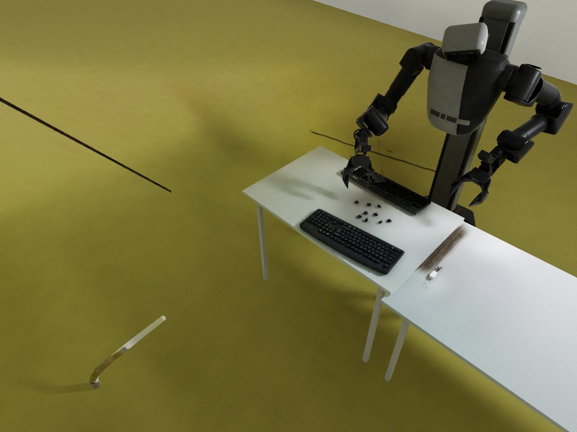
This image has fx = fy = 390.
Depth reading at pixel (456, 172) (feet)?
6.9
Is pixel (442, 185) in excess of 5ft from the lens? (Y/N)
Y.
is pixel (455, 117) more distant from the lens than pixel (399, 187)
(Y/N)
N.
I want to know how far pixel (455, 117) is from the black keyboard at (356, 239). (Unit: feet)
2.3
